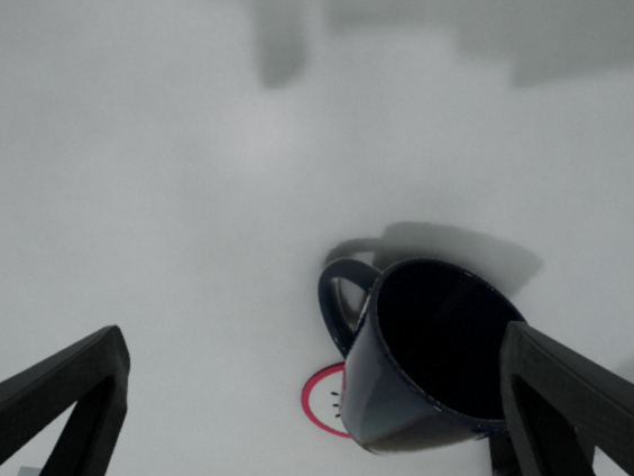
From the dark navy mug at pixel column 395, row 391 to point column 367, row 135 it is 113 millimetres.
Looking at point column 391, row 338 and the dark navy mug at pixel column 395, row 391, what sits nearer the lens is the dark navy mug at pixel column 395, row 391.
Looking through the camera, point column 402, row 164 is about 191 millimetres away.
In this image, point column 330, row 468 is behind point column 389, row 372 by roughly 198 millimetres.
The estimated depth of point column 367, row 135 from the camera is 184 millimetres.
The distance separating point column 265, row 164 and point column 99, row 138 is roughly 82 millimetres.
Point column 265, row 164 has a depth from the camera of 195 millimetres.
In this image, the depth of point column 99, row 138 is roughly 192 millimetres.
